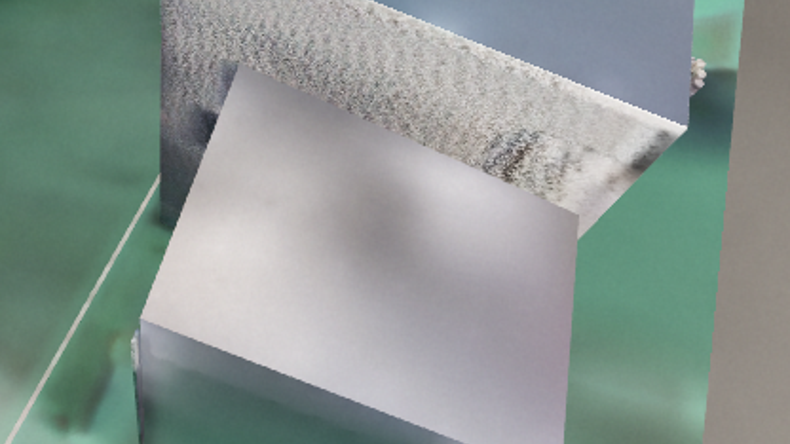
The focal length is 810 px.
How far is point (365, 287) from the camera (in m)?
0.461
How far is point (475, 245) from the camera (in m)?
0.494
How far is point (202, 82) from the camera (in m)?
0.610
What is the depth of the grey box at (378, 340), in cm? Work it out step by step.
Real span ≈ 23.9 cm
Edge pixels: (163, 256), (565, 413)
Span in pixels = √((565 - 163)² + (413 - 256)²) = 432 px
Distance = focal length × real span / span in pixels = 810 × 23.9 / 432 = 44.8 cm
